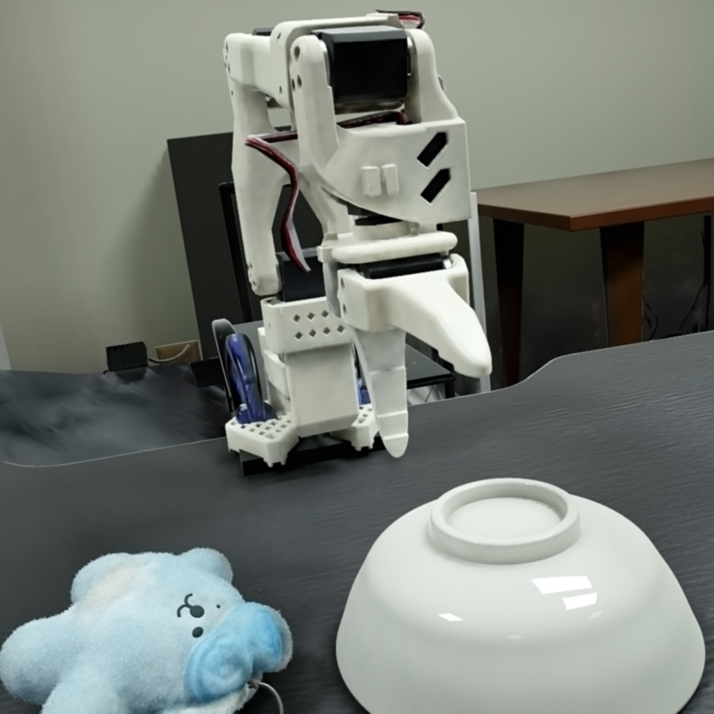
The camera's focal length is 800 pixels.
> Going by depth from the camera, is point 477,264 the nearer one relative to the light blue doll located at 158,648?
No.
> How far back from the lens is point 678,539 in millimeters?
Roughly 366 mm from the viewpoint.
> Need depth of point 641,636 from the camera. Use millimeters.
Depth: 259 mm.
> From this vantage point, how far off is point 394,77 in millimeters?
The camera is 305 mm from point 394,77.
